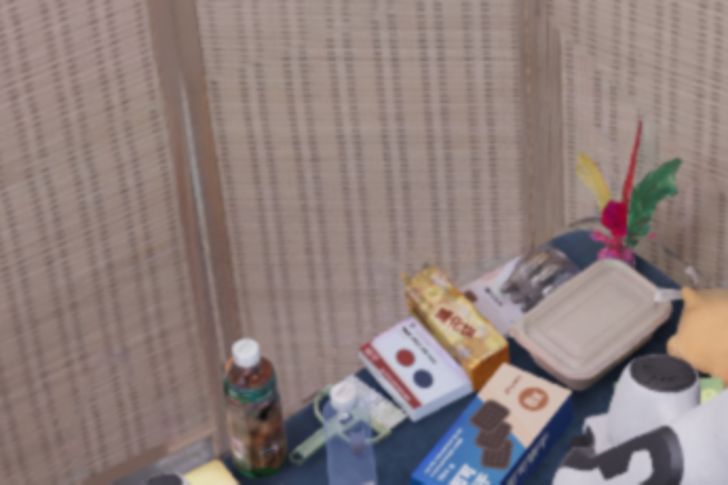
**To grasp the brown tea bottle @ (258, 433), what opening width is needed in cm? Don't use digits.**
Six centimetres

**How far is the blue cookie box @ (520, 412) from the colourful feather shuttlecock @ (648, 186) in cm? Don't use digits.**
Thirty-eight centimetres

